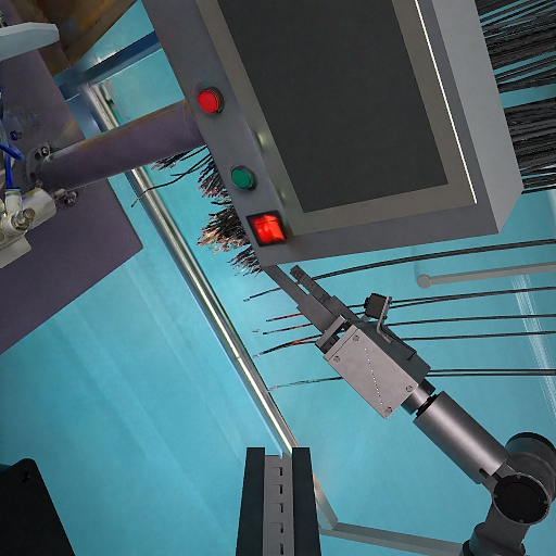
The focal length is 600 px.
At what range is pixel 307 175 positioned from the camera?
1.330ft

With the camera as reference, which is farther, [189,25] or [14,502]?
[14,502]

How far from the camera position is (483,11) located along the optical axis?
0.541 meters

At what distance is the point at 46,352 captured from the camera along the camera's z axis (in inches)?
45.36

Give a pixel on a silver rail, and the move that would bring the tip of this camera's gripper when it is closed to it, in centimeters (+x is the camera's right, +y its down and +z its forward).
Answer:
(275, 421), offset (-0.6, 27.4, 119.4)

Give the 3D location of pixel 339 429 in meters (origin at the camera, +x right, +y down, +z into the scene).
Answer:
(0.189, 0.466, 1.859)

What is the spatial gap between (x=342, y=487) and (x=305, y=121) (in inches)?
64.52

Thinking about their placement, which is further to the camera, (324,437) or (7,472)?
(324,437)

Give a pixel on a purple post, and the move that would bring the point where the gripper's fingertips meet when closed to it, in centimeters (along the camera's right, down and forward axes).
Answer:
(90,154), offset (-16.9, -15.1, 42.3)

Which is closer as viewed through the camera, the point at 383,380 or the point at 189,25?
the point at 189,25

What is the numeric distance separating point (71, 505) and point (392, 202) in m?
1.024

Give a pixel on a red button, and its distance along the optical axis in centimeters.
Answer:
(207, 100), 41.2 centimeters

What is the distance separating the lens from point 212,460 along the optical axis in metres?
1.445

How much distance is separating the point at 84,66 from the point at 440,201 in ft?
3.709

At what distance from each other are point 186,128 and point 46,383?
0.831 meters

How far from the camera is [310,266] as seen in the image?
1836mm

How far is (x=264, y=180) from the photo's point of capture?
432 mm

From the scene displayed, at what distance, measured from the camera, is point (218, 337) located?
124.4cm

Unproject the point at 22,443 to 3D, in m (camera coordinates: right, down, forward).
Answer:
(-0.464, 0.301, 1.097)

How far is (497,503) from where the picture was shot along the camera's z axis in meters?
0.562
